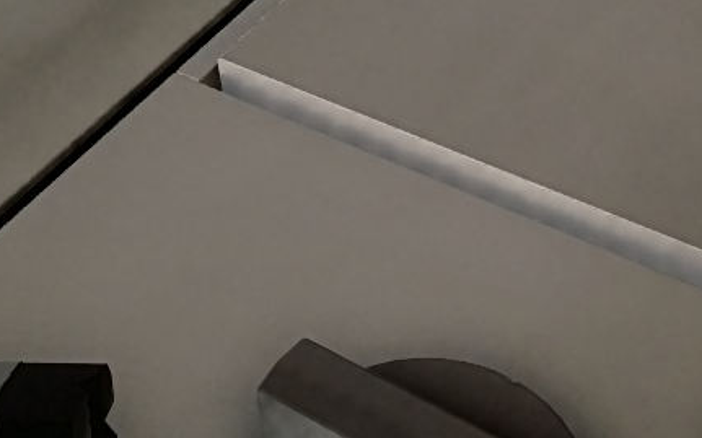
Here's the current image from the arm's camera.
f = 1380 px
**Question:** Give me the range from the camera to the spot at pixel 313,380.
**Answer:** About 162 millimeters.

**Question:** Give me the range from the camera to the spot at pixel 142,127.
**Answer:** About 231 millimeters.

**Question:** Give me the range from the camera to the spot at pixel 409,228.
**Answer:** About 212 millimeters.

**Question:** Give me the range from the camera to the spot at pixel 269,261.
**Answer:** About 209 millimeters.

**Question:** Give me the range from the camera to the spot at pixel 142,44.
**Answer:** About 247 millimeters.

